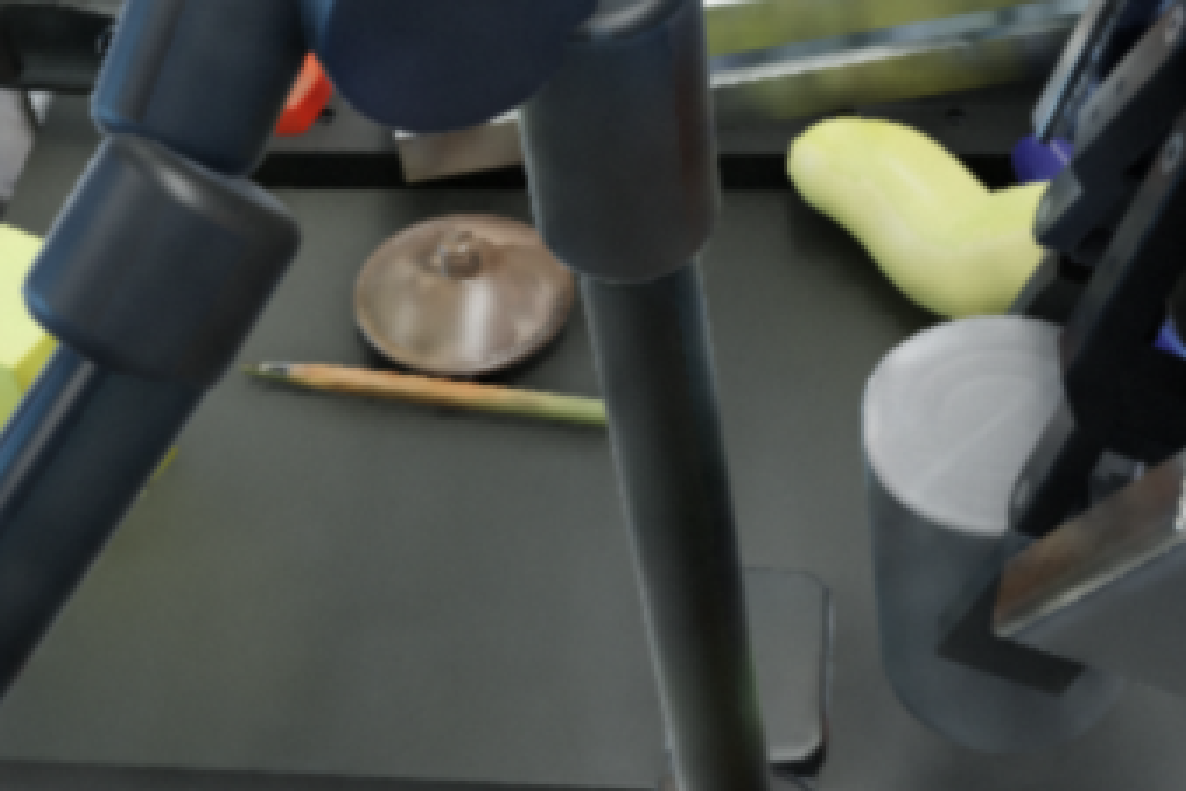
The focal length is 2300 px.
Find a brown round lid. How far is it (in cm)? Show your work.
Pixel: (407, 292)
Edges: (353, 294), (573, 294)
Span in pixels = 573 - 353 = 220 px
Physical span: about 5.0 cm
Depth = focal length * physical span / span in pixels = 2300 * 5.0 / 220 = 52.3 cm
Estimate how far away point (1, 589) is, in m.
0.252
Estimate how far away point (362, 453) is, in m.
0.500
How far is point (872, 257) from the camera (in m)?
0.530
